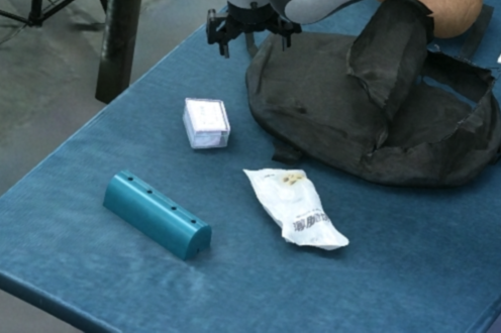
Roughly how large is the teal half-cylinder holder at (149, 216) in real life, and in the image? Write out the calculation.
Physical size ≈ 17.9 cm
Edges: (109, 183), (204, 249)
Size in pixels = √((204 - 109)² + (249 - 183)²) = 116 px
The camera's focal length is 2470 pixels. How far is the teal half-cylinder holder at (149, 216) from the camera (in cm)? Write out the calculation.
Depth = focal length × physical size / size in pixels = 2470 × 17.9 / 116 = 381.1 cm
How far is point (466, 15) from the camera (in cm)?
420.6
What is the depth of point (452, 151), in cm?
394.1
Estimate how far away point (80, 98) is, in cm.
534.7
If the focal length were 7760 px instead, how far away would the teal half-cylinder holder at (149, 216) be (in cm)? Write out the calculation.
Depth = focal length × physical size / size in pixels = 7760 × 17.9 / 116 = 1197.4 cm
